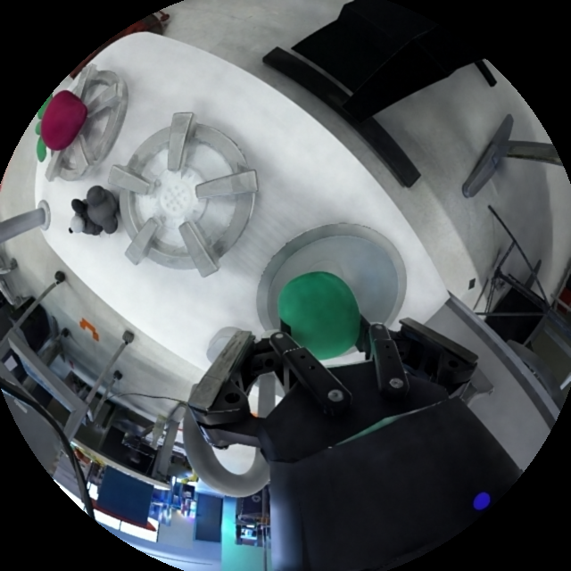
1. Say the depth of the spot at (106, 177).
136mm
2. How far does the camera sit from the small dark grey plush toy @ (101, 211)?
128mm
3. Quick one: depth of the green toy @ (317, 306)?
128mm
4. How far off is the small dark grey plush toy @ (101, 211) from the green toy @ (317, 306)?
204mm
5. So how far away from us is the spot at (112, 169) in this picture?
114mm
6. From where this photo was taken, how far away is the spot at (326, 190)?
162mm
